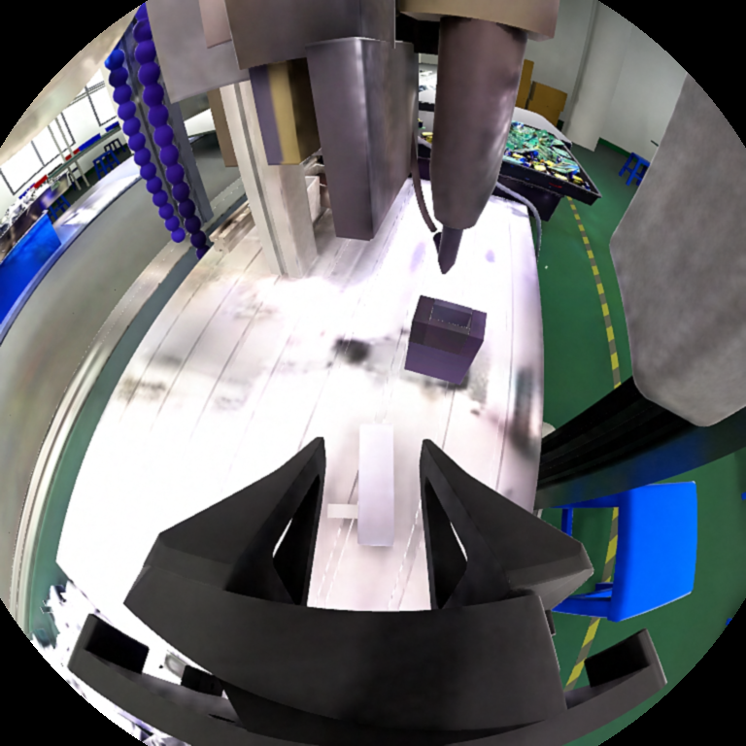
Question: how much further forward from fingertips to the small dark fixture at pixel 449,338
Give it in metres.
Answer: Moving straight along its axis, the tool tip reaches the level of the small dark fixture at pixel 449,338 after 0.049 m.

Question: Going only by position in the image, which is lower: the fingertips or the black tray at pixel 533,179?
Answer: The fingertips are lower in the image.

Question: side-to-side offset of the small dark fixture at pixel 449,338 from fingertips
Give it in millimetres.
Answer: The left/right gap between the gripper fingers and the small dark fixture at pixel 449,338 measures 37 mm right.

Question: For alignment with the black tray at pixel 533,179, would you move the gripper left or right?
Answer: Relative to my fingers, the black tray at pixel 533,179 is on my right.

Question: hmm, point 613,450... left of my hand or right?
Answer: Point 613,450 lies to the gripper's right.

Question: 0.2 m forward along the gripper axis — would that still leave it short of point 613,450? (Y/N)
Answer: N

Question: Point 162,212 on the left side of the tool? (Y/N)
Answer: Y

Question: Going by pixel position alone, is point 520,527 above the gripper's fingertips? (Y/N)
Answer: N.

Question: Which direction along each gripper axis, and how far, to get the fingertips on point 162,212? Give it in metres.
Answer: The hand-frame displacement from the fingertips to point 162,212 is 0.257 m left, 0.133 m up and 0.228 m forward.

